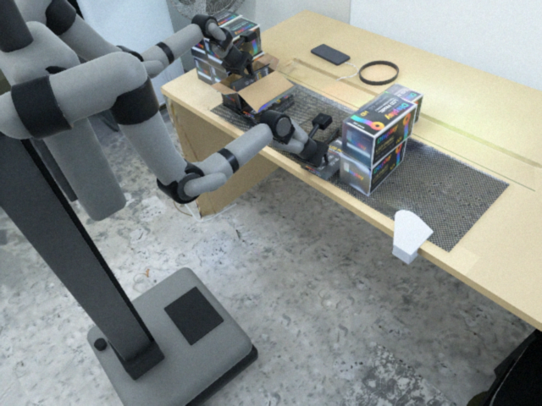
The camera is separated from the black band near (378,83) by 5 ft.
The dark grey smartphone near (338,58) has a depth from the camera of 6 ft.
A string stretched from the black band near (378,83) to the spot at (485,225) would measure 2 ft.
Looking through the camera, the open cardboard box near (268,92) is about 5 ft away.
